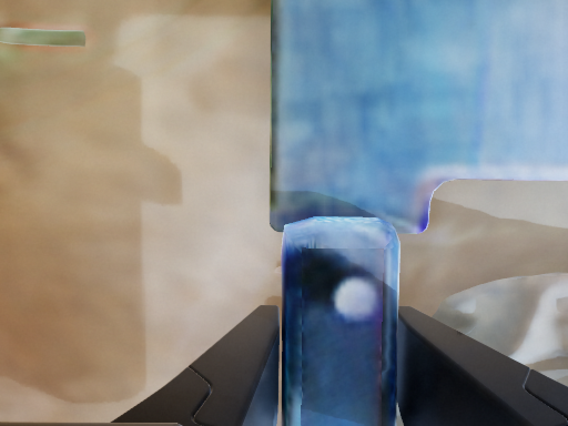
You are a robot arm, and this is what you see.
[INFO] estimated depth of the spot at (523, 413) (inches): 2.4
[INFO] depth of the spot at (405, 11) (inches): 3.3
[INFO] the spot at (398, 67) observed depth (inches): 3.4
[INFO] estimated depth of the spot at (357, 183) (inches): 3.6
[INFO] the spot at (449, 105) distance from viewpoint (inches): 3.5
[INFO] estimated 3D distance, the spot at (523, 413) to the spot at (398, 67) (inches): 2.2
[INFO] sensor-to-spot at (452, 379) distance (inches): 3.0
